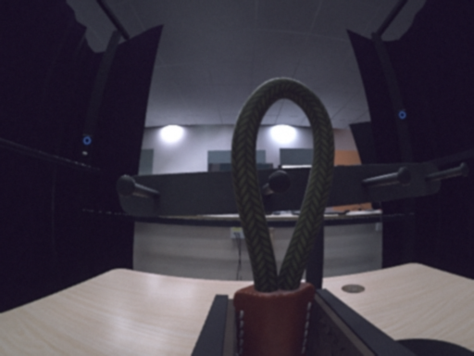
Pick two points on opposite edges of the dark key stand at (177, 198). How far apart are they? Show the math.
Real size ~ 2.5 cm
Edges: (176, 173), (178, 215)
Size in the image = sqrt((178 - 176)**2 + (215 - 173)**2) = 42 px
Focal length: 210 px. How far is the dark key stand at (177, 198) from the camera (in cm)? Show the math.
Depth = focal length * real size / size in the image = 210 * 2.5 / 42 = 12.5 cm
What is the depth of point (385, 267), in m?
1.096
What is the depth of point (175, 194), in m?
0.123
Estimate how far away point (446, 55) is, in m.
0.744
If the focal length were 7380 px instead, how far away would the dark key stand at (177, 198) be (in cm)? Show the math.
Depth = focal length * real size / size in the image = 7380 * 2.5 / 42 = 439.3 cm
